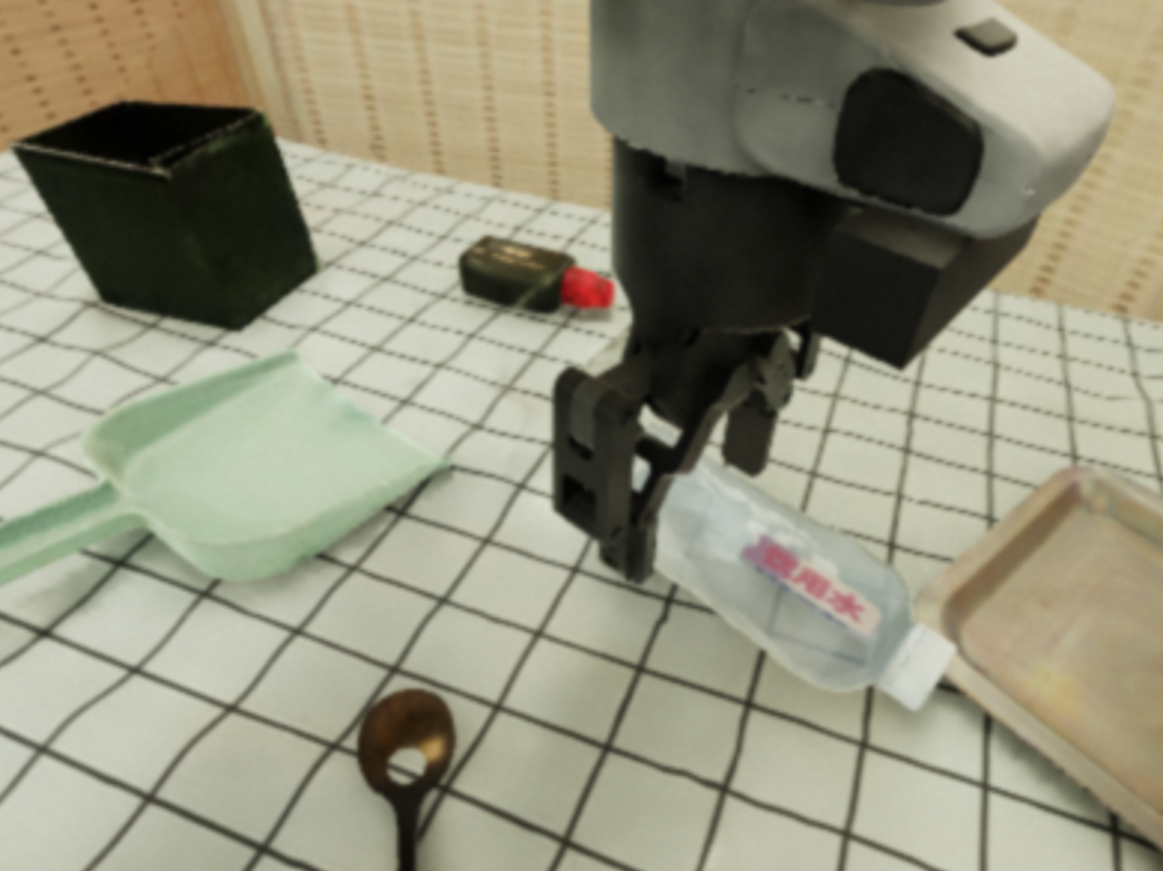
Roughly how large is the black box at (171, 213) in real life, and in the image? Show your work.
True size ~ 15.7 cm
Endpoints: (126, 98), (215, 327)
Apparent size = sqrt((215 - 126)**2 + (327 - 98)**2) = 246 px
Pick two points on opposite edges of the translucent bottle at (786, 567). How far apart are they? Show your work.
True size ~ 5.4 cm
Endpoints: (743, 632), (816, 522)
Apparent size = sqrt((816 - 743)**2 + (632 - 522)**2) = 132 px
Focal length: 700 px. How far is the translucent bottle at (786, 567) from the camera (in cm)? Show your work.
Distance = focal length * true size / apparent size = 700 * 5.4 / 132 = 28.6 cm
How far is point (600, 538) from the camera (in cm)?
23.0
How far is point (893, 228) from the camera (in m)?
0.152
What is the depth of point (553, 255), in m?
0.484
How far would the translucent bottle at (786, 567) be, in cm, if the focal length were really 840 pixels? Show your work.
Distance = focal length * true size / apparent size = 840 * 5.4 / 132 = 34.4 cm
